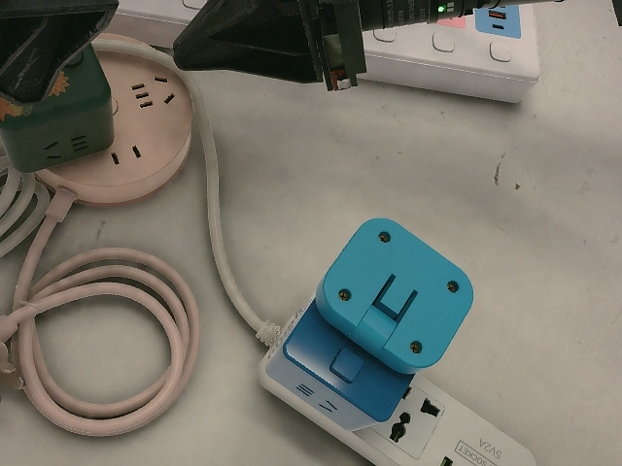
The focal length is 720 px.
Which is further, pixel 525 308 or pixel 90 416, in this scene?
pixel 525 308

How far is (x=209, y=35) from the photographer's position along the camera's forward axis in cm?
36.3

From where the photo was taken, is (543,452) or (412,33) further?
(412,33)

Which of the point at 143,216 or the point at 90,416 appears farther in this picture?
the point at 143,216

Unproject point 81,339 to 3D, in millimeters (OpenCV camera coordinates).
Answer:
(-128, 59, 399)

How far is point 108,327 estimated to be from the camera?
1.327ft

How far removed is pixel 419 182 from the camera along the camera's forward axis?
48.3cm

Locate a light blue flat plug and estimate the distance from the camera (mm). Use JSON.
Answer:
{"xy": [391, 268], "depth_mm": 336}

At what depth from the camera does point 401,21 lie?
33.7 cm

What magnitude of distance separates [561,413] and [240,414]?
0.659 ft

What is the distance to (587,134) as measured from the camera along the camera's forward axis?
0.53 m

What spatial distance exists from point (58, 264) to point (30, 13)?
21.3 cm

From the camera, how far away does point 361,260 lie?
334 millimetres

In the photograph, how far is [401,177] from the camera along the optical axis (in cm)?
48.1

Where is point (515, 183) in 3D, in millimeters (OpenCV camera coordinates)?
(142, -35, 500)

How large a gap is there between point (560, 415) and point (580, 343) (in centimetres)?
5.1

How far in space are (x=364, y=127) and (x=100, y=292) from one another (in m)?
0.21

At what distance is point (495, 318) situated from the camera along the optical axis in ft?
1.51
